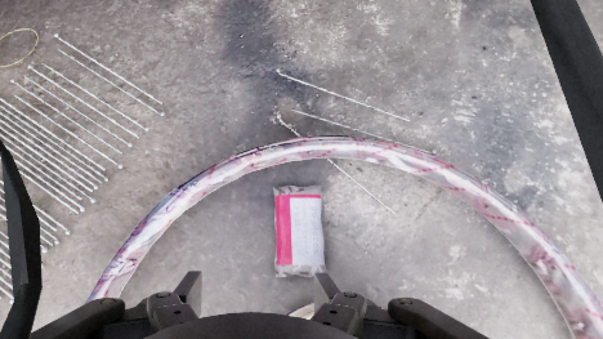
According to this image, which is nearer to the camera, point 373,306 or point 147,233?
point 373,306

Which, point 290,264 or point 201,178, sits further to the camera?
point 290,264

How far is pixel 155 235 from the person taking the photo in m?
0.299

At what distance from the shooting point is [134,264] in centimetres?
29.2

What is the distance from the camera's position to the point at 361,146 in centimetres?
33.6

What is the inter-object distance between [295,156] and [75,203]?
23.0cm

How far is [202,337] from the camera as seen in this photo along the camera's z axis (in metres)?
0.047

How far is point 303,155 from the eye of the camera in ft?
1.111

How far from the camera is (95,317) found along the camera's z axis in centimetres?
11.0

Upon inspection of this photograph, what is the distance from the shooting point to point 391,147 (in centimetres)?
33.6

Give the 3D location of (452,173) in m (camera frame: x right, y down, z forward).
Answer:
(0.137, 0.003, 0.341)

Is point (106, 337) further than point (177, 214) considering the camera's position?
No

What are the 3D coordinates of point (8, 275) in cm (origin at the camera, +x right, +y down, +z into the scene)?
(-28.2, 10.2, 30.7)

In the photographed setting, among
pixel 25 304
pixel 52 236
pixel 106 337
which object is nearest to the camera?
pixel 25 304

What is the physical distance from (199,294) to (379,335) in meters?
0.085

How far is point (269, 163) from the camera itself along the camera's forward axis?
0.333m

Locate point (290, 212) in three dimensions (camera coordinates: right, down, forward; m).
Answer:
(-0.013, 0.042, 0.349)

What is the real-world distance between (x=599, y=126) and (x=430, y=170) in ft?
1.011

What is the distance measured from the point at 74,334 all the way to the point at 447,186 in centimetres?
32.9

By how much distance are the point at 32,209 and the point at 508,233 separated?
1.235 feet

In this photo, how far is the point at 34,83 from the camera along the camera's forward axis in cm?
35.9

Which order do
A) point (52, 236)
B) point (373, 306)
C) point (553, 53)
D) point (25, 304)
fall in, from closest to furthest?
point (553, 53) < point (25, 304) < point (373, 306) < point (52, 236)
